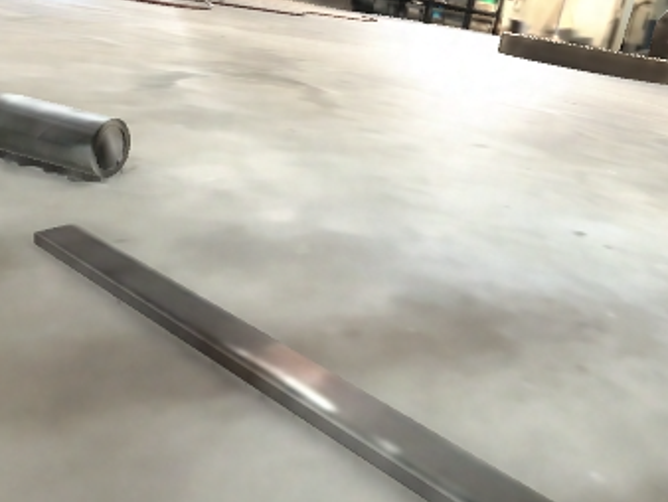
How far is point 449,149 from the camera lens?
0.487 metres

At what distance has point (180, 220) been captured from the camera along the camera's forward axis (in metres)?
0.263

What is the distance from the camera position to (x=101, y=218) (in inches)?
9.91

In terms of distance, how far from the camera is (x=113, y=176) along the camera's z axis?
30.0 centimetres

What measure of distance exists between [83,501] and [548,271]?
8.69 inches

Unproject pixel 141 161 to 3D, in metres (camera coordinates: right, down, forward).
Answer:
(-0.113, -0.054, 0.330)

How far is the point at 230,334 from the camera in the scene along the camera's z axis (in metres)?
0.179

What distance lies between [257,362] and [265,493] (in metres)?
0.041

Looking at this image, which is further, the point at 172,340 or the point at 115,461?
the point at 172,340

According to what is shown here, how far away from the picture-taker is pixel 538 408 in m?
0.179

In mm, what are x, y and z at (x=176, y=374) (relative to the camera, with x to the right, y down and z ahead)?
(-45, 34, 167)

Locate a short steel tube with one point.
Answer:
(70,147)

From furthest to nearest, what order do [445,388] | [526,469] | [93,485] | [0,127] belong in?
[0,127] > [445,388] > [526,469] > [93,485]

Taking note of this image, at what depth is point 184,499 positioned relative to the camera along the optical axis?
13.1 centimetres

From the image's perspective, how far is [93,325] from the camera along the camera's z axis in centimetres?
18.2

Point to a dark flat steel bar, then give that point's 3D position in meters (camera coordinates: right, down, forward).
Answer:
[453,489], at (0.028, 0.055, 0.138)

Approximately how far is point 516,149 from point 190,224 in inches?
14.77

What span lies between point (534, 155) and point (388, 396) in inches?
16.20

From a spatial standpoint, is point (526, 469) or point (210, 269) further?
point (210, 269)
